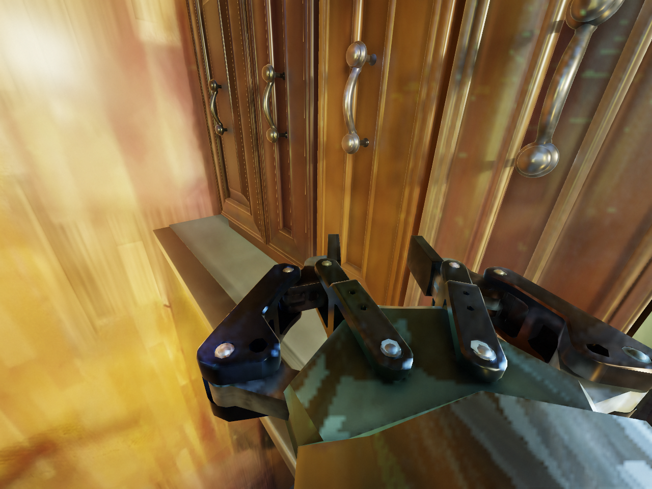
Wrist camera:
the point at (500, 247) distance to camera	21.1 cm
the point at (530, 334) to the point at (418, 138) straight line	18.3 cm
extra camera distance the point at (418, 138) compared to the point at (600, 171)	7.7 cm
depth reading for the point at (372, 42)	24.5 cm
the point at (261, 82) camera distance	38.8 cm
